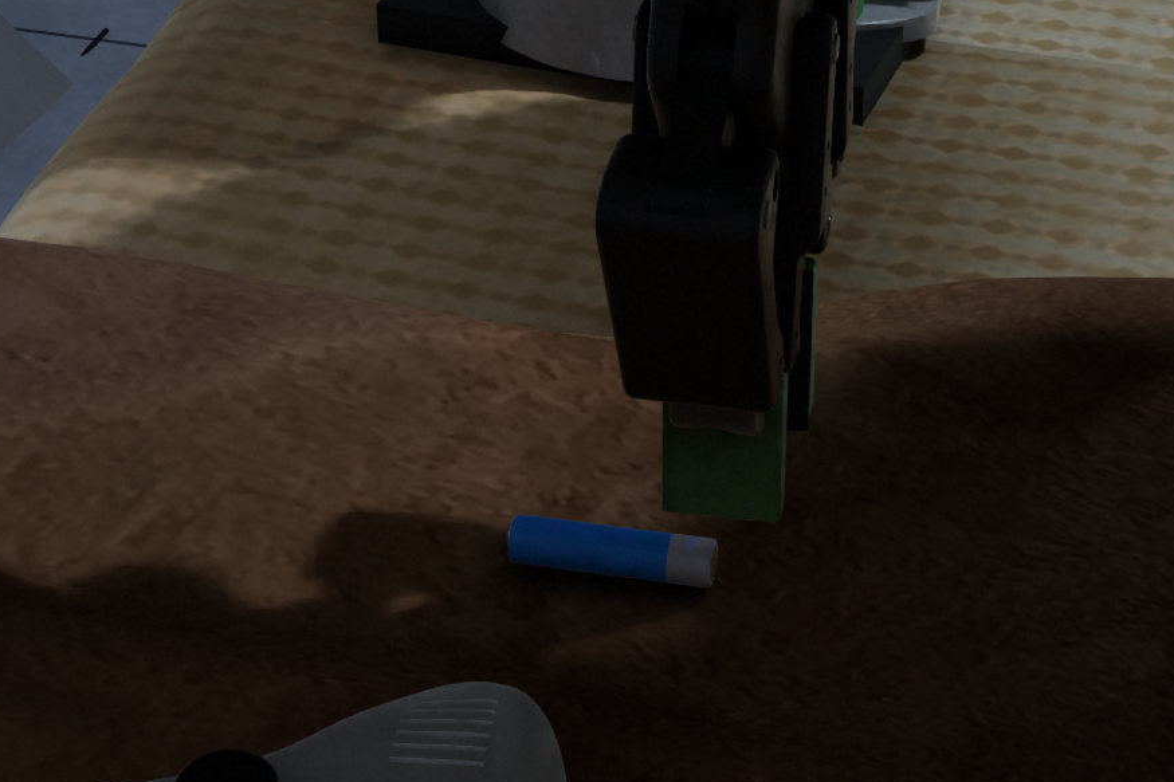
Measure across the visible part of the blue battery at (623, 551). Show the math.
Actual size ≈ 4.5 cm
Endpoints: (507, 537), (716, 563)
Size in pixels = sqrt((716 - 507)^2 + (563 - 537)^2) = 211 px
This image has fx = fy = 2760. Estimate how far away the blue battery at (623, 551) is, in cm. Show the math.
Depth = focal length * actual size / size in pixels = 2760 * 4.5 / 211 = 58.9 cm
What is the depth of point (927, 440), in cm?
62.4
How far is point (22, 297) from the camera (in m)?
0.671
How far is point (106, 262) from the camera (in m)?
0.687
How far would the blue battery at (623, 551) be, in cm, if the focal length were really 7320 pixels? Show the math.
Depth = focal length * actual size / size in pixels = 7320 * 4.5 / 211 = 156.1 cm
